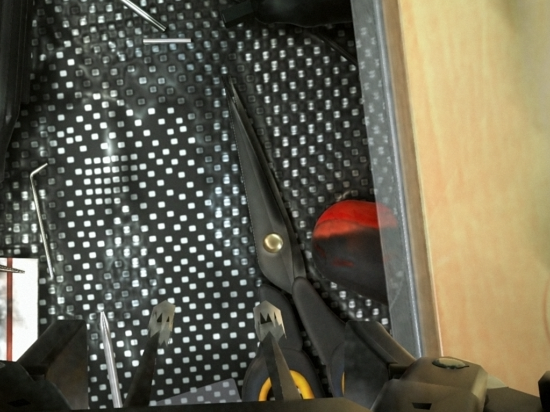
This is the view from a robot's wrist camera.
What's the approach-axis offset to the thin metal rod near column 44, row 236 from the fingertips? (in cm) 17.5 centimetres
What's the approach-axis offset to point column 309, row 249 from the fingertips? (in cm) 17.6 centimetres
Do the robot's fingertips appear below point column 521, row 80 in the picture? Yes
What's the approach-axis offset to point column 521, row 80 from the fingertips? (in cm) 5.2 centimetres
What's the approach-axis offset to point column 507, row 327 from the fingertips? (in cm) 5.2 centimetres
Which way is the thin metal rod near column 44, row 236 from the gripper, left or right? Left
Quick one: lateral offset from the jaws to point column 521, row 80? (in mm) Right: 82 millimetres
